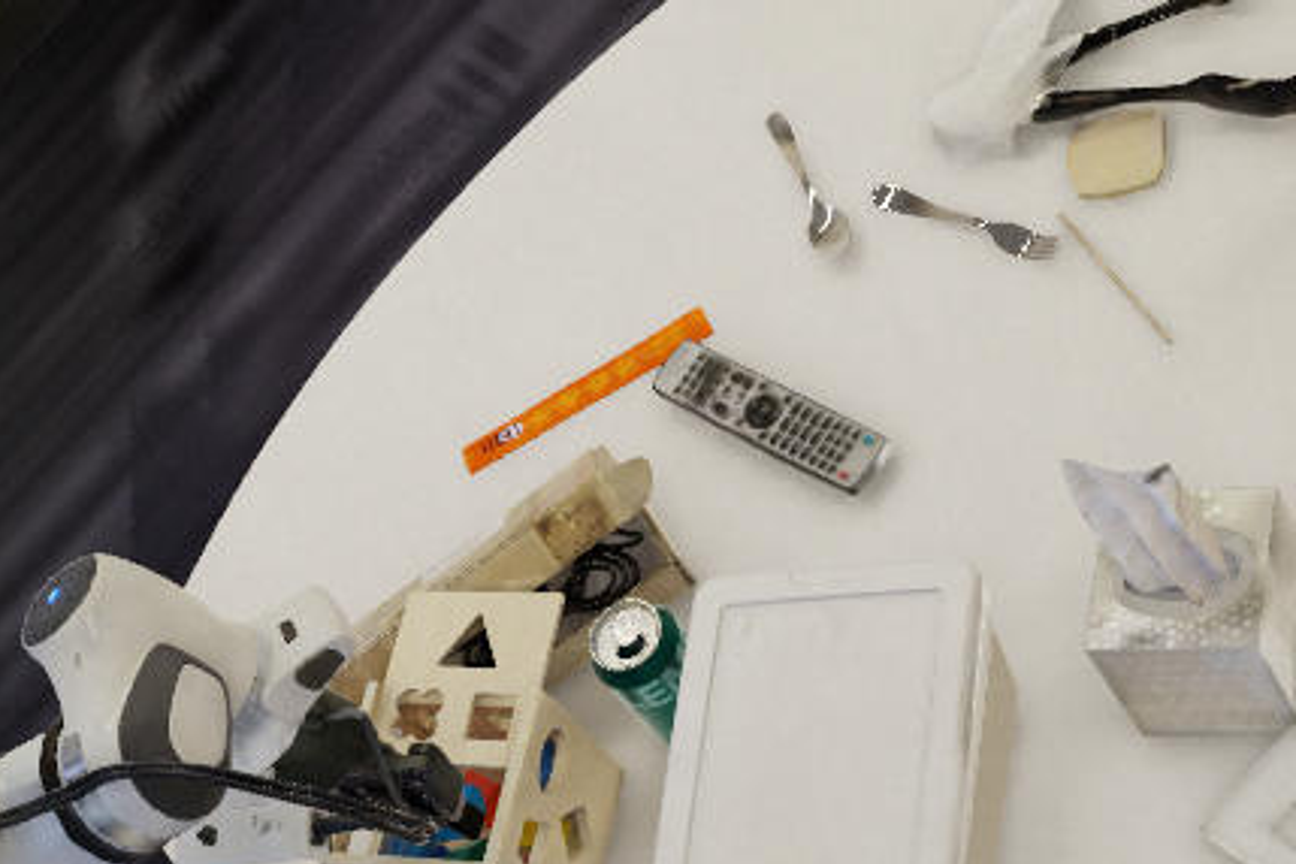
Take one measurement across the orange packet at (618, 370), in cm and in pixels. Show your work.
True size ~ 21.6 cm
Edges: (465, 461), (706, 319)
Size in pixels = sqrt((706 - 465)**2 + (461 - 319)**2) = 280 px
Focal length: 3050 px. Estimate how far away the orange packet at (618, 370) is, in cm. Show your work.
Distance from the camera = focal length * true size / size in pixels = 3050 * 21.6 / 280 = 235.3 cm
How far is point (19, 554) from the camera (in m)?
3.606
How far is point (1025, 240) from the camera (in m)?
2.219
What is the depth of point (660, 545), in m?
2.188
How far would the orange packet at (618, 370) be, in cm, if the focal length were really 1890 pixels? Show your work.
Distance from the camera = focal length * true size / size in pixels = 1890 * 21.6 / 280 = 145.8 cm
